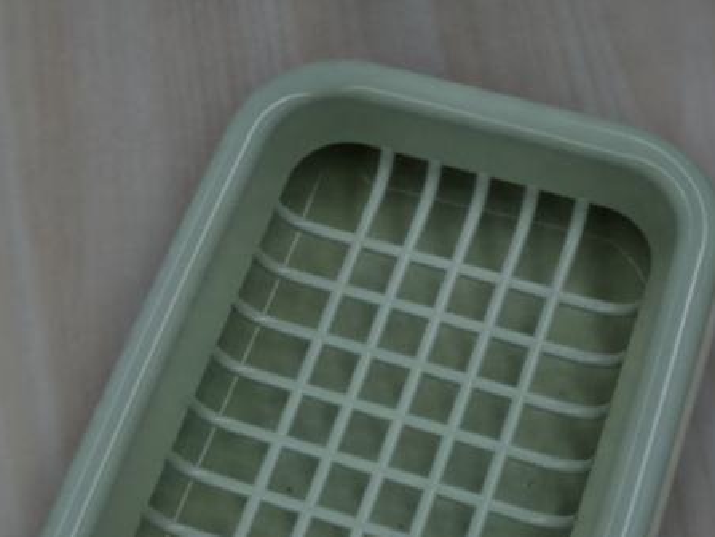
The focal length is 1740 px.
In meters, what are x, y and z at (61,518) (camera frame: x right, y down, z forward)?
(-0.044, 0.037, 0.259)

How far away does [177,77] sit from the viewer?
33.8 cm

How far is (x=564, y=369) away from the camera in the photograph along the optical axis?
0.986ft

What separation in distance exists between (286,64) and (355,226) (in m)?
0.041

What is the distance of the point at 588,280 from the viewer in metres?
0.309

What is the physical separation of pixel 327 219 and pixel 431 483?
0.207 ft

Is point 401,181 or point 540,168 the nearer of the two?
point 540,168

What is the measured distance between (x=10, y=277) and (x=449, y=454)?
93 mm

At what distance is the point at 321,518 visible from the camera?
10.77 inches

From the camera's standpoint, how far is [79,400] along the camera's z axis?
0.306m

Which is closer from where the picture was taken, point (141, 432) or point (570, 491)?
point (141, 432)

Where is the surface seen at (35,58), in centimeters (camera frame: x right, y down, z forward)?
(-6.4, -4.2, 34.3)

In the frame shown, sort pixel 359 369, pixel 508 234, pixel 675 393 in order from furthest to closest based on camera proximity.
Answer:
pixel 508 234, pixel 359 369, pixel 675 393

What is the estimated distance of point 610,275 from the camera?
309 mm

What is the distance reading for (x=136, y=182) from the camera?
0.327m

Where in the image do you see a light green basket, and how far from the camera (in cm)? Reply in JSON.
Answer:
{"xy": [501, 141], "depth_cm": 29.1}

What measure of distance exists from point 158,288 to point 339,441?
0.038 m

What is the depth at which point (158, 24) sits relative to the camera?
34.5cm
